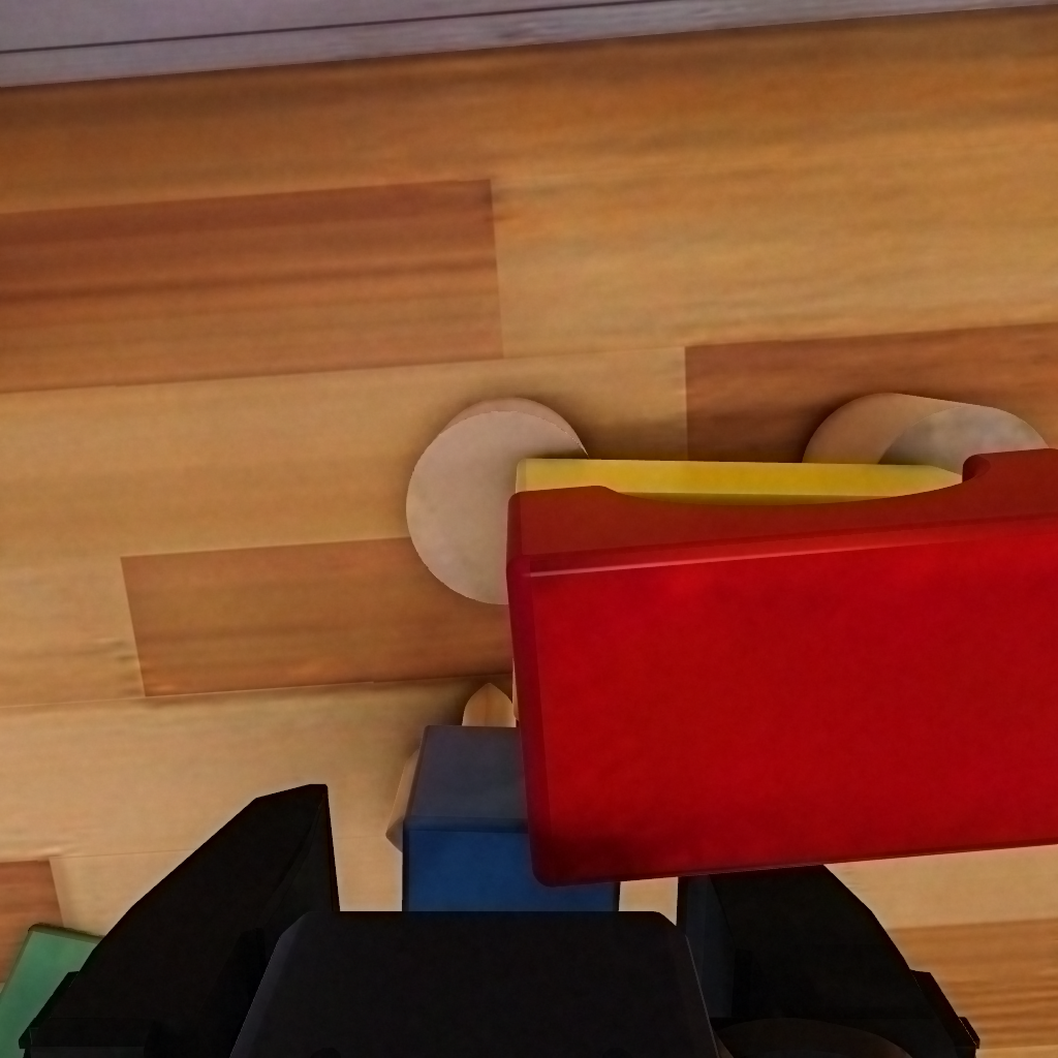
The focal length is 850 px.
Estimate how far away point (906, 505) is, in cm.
7.2
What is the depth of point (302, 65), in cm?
13.8
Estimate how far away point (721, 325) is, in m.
0.147
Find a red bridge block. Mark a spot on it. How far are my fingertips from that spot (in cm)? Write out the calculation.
Where the fingertips would meet: at (507, 851), depth ≈ 12.9 cm
Red bridge block: at (815, 708), depth ≈ 6.8 cm
Ahead = object depth - fingertip depth = 6.8 - 12.9 = -6.1 cm
Right of the fingertips ≈ 2.6 cm
Down from the fingertips ≈ -3.5 cm
Distance = √(ahead² + right² + down²) = √((-6.1)² + 2.6² + (-3.5)²) = 7.5 cm
